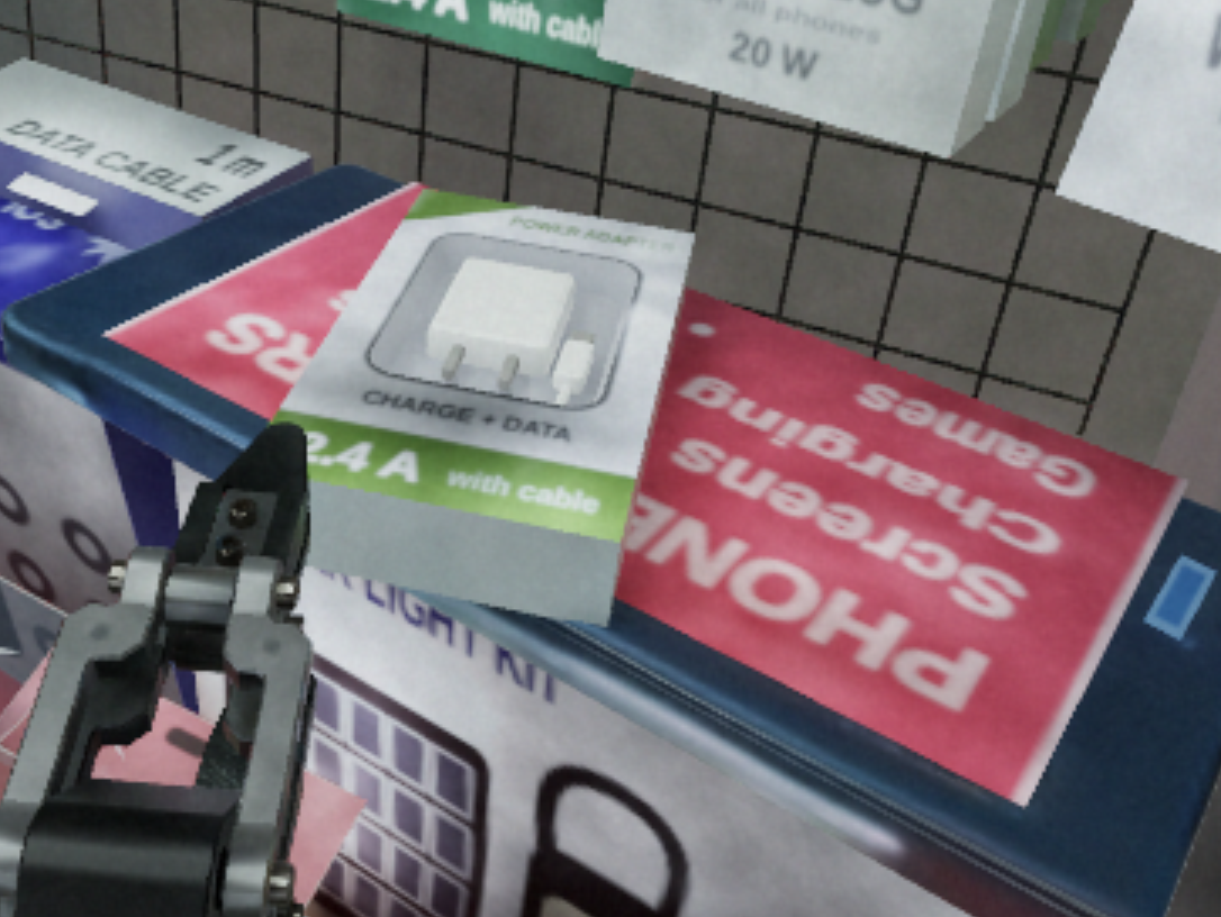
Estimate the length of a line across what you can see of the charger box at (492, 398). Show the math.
Actual size ≈ 9.3 cm
Endpoints: (310, 360), (653, 432)
Apparent size = sqrt((653 - 310)^2 + (432 - 360)^2) = 350 px
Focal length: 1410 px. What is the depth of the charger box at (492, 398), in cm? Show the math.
Distance = focal length * actual size / apparent size = 1410 * 9.3 / 350 = 37.5 cm
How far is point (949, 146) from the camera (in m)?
0.31
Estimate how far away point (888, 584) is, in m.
0.35
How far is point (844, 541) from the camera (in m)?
0.37
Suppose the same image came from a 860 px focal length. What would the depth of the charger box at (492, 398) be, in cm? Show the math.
Distance = focal length * actual size / apparent size = 860 * 9.3 / 350 = 22.9 cm
